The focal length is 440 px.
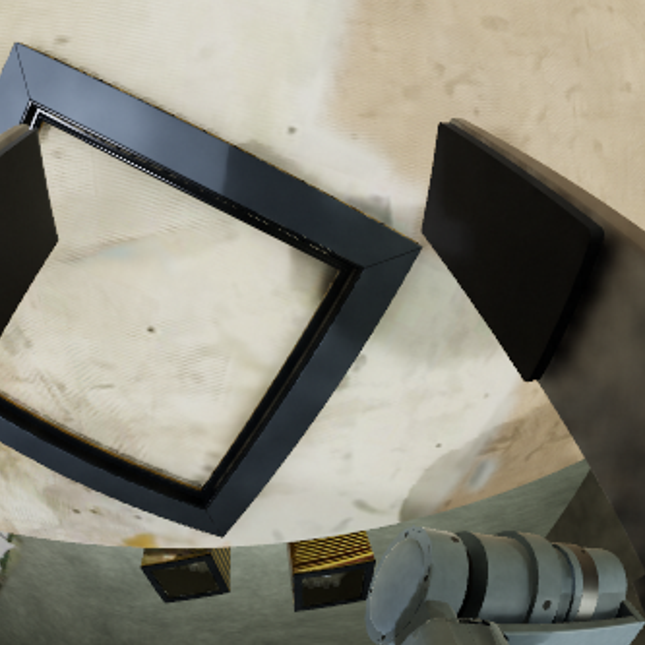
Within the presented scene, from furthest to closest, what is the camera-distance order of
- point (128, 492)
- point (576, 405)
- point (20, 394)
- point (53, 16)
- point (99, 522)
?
point (99, 522)
point (128, 492)
point (20, 394)
point (53, 16)
point (576, 405)

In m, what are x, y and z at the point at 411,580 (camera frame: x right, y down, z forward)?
(0.045, 0.122, 0.183)

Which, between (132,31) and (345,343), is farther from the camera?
(345,343)

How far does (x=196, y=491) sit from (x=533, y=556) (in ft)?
0.612

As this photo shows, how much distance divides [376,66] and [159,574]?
4.240 feet

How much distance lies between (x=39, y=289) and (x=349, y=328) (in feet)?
0.501

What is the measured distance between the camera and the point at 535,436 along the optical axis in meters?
0.288

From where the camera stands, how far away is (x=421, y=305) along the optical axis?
8.85 inches

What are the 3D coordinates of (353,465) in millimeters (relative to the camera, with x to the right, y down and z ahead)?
(21, 88, 261)

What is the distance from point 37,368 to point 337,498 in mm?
194

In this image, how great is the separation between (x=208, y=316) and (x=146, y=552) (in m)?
1.176

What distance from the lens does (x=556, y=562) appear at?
18.7 centimetres

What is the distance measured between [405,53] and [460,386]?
7.16 inches

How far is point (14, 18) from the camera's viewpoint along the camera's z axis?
130 millimetres

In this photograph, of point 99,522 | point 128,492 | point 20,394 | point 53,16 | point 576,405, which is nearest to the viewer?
point 576,405

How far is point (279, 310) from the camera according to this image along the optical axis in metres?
0.211

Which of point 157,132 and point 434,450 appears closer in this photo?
point 157,132

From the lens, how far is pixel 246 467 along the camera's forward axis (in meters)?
0.232

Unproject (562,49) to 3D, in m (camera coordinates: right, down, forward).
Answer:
(0.141, -0.136, 0.185)

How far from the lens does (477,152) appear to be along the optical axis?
7.6 cm

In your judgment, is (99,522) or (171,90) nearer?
(171,90)

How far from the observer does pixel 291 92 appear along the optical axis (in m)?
0.172

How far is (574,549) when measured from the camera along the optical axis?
207 mm
